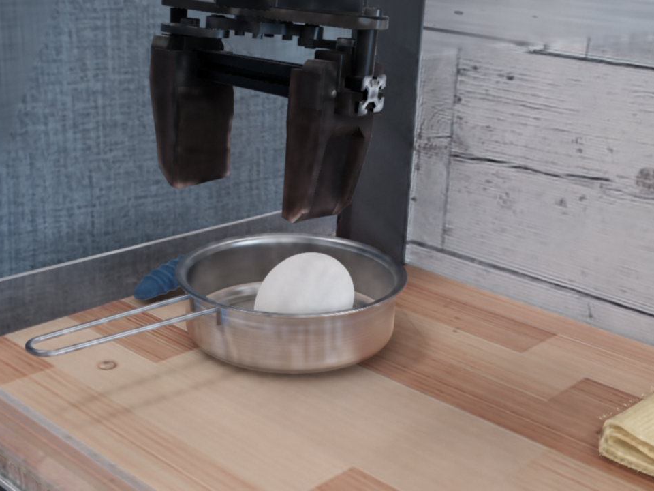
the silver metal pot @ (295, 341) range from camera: 39.4 cm
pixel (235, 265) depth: 47.0 cm
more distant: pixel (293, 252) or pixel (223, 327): Pixel (293, 252)
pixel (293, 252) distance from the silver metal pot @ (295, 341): 9.0 cm
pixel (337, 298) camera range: 39.9 cm
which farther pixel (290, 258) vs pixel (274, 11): Pixel (290, 258)
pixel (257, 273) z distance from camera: 47.7 cm
